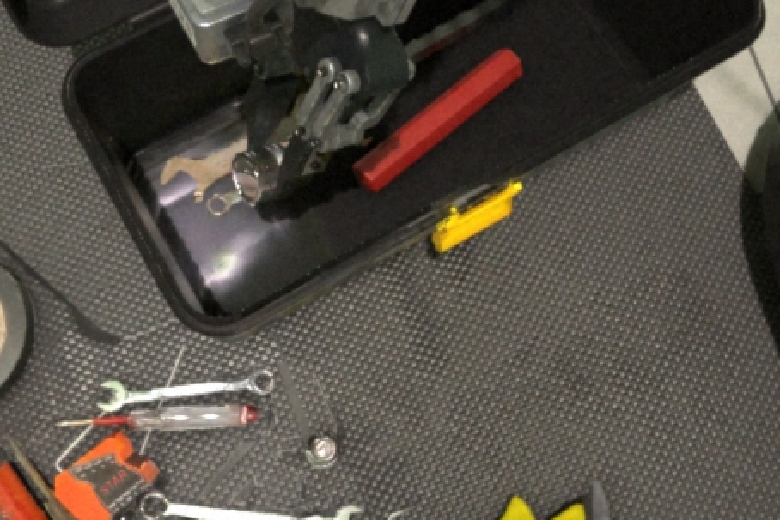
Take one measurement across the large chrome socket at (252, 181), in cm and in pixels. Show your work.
Physical size ≈ 3.3 cm
Edge pixels: (247, 203), (261, 146)
Apparent size = √((261 − 247)² + (203 − 146)²) = 59 px
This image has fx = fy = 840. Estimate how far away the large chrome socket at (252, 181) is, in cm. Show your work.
Depth = focal length × physical size ÷ apparent size = 840 × 3.3 ÷ 59 = 47.0 cm
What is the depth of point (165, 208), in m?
0.582
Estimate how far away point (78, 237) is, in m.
0.580
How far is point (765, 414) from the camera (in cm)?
54.3
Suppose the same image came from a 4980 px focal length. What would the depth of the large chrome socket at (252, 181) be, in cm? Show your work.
Depth = focal length × physical size ÷ apparent size = 4980 × 3.3 ÷ 59 = 278.5 cm
